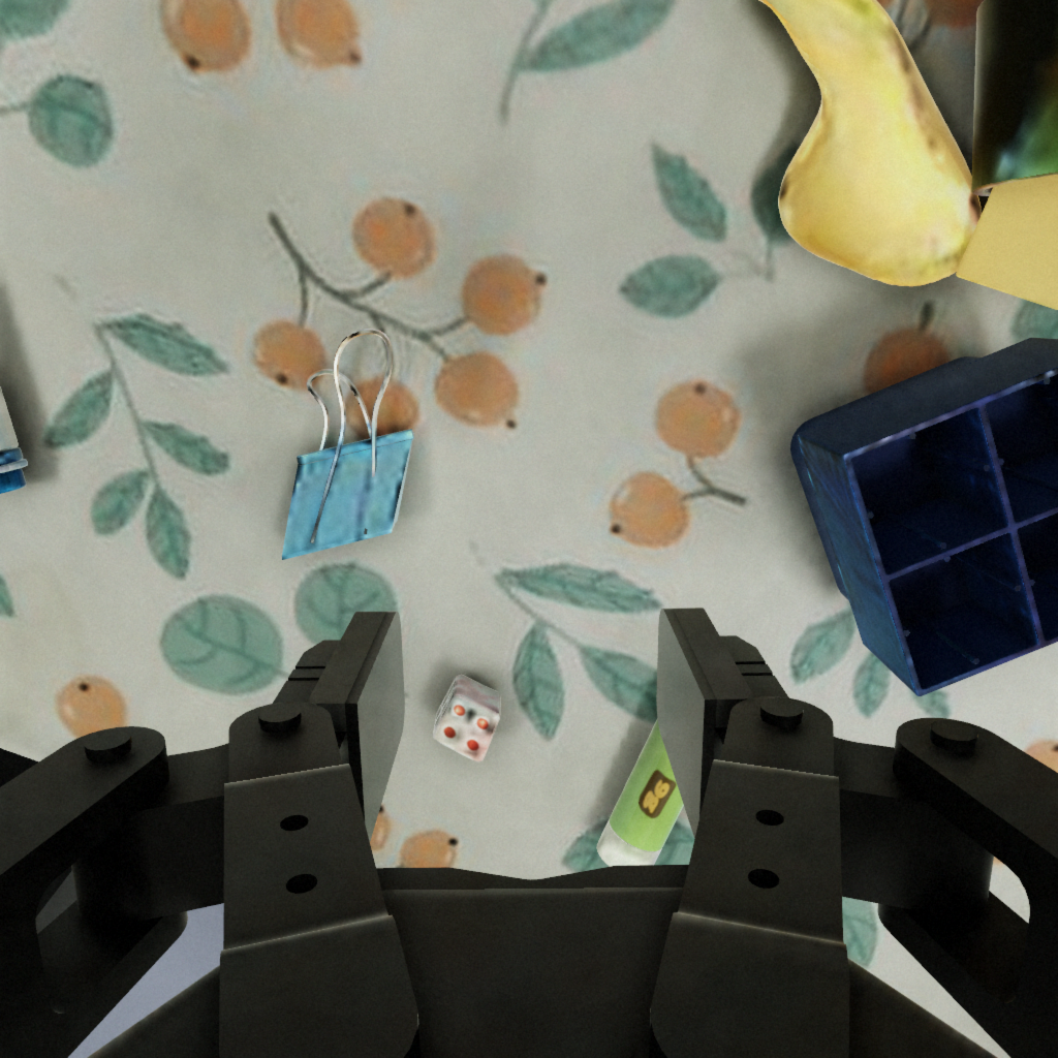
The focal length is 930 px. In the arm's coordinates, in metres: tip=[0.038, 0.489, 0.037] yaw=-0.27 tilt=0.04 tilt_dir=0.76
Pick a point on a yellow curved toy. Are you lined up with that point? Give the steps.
Yellow curved toy: pixel (860, 199)
Spot straight below the gripper: (520, 516)
Error right in the image ≈ 0.084 m
Error up in the image ≈ 0.083 m
Image right, in the arm's axes = (cos(yaw), sin(yaw)) = (cos(-0.27), sin(-0.27)) = (0.964, -0.267)
Image up, in the arm's axes = (-sin(yaw), cos(yaw)) = (0.267, 0.964)
Move = error right * image right + error up * image up = 0.084 * (0.964, -0.267) + 0.083 * (0.267, 0.964) = (0.103, 0.058) m
New position = tip + move = (0.038, 0.489) + (0.103, 0.058) = (0.141, 0.547) m
Distance to move = sqrt(0.103^2 + 0.058^2) = 0.118 m
Lined up (within 0.02 m)? 0.118 >= 0.02, so no
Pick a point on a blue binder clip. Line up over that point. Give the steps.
Blue binder clip: pixel (338, 497)
Spot straight below the gripper: (520, 516)
Error right in the image ≈ -0.050 m
Error up in the image ≈ 0.009 m
Image right, in the arm's axes = (cos(yaw), sin(yaw)) = (cos(-0.27), sin(-0.27)) = (0.964, -0.267)
Image up, in the arm's axes = (-sin(yaw), cos(yaw)) = (0.267, 0.964)
Move = error right * image right + error up * image up = -0.050 * (0.964, -0.267) + 0.009 * (0.267, 0.964) = (-0.046, 0.022) m
New position = tip + move = (0.038, 0.489) + (-0.046, 0.022) = (-0.008, 0.511) m
Distance to move = sqrt((-0.046)^2 + 0.022^2) = 0.051 m
Lined up before the move (within 0.02 m)? 0.051 >= 0.02, so no
